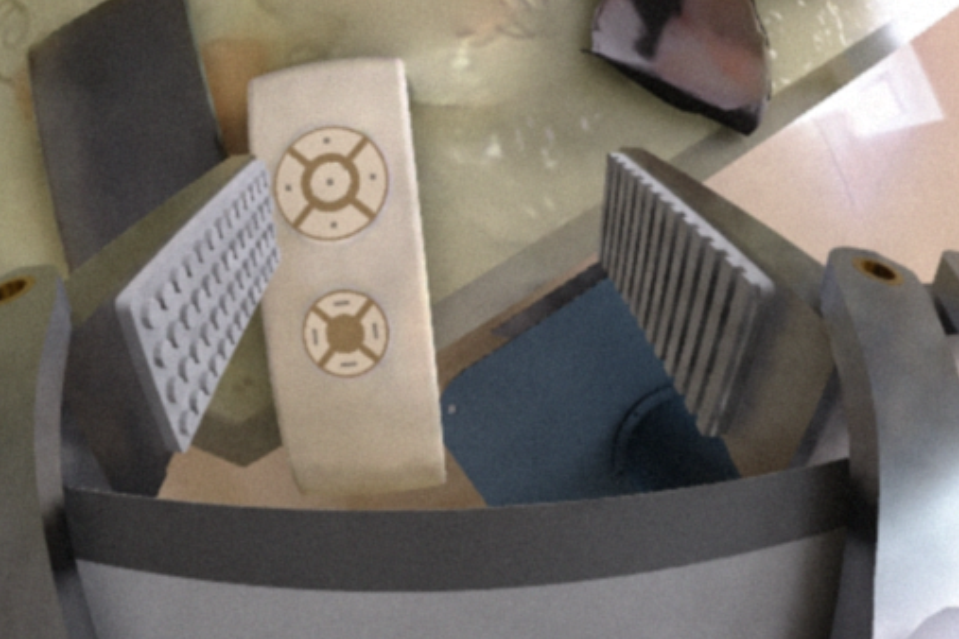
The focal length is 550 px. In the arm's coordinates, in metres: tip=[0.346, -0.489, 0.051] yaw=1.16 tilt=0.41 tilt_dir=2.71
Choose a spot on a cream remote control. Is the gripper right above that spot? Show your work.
Cream remote control: at (354, 413)
Spot straight below the gripper: (433, 215)
Offset right in the picture ≈ -0.024 m
Offset up in the picture ≈ -0.056 m
Picture right, in the arm's axes = (cos(yaw), sin(yaw)) = (cos(1.16), sin(1.16)) = (0.399, 0.917)
Picture up, in the arm's axes = (-sin(yaw), cos(yaw)) = (-0.917, 0.399)
Move = offset right × picture right + offset up × picture up = -0.024 × (0.399, 0.917) + (-0.056) × (-0.917, 0.399) = (0.042, -0.044) m
Goal = tip + move = (0.346, -0.489) + (0.042, -0.044) = (0.388, -0.533) m
Length of the move = √(0.042² + (-0.044)²) = 0.061 m
Lined up (within 0.02 m)? 0.061 ≥ 0.02, so no
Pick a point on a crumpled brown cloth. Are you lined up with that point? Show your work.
Crumpled brown cloth: at (659, 16)
Spot straight below the gripper: (433, 215)
Offset right in the picture ≈ 0.076 m
Offset up in the picture ≈ 0.068 m
Picture right, in the arm's axes = (cos(yaw), sin(yaw)) = (cos(1.16), sin(1.16)) = (0.399, 0.917)
Picture up, in the arm's axes = (-sin(yaw), cos(yaw)) = (-0.917, 0.399)
Move = offset right × picture right + offset up × picture up = 0.076 × (0.399, 0.917) + 0.068 × (-0.917, 0.399) = (-0.032, 0.097) m
Goal = tip + move = (0.346, -0.489) + (-0.032, 0.097) = (0.314, -0.392) m
Length of the move = √((-0.032)² + 0.097²) = 0.102 m
Lined up (within 0.02 m)? 0.102 ≥ 0.02, so no
